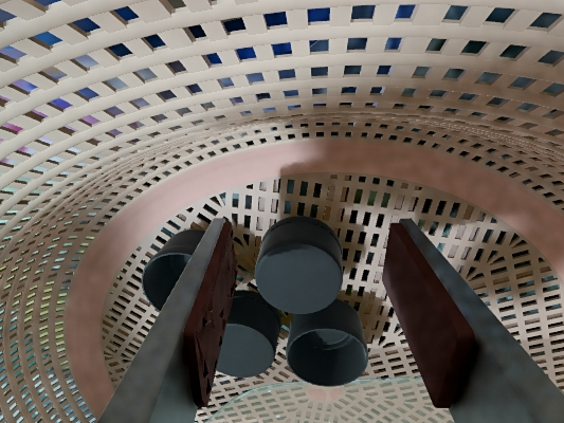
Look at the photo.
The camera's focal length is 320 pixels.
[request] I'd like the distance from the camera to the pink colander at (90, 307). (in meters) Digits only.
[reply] 0.158
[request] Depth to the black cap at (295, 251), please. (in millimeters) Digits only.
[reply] 110
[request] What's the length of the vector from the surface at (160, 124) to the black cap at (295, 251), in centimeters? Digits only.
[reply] 6.2
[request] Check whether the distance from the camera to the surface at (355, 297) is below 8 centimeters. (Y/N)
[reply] N
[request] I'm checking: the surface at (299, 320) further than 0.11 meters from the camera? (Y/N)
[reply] Y
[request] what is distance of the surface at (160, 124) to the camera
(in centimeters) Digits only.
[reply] 6.6
